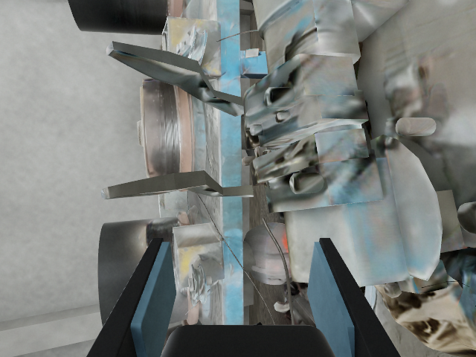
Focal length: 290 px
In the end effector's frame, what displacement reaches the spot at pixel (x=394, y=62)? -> Right: 14.8 cm / up: 7.1 cm / forward: 20.1 cm.
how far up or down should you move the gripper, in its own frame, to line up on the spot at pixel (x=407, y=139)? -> Up: 0.6 cm.
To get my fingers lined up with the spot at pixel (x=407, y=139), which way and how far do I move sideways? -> Right: 15.6 cm.
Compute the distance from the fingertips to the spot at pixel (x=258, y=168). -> Approx. 13.1 cm.
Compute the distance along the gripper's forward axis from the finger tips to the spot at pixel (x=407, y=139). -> Approx. 16.4 cm.
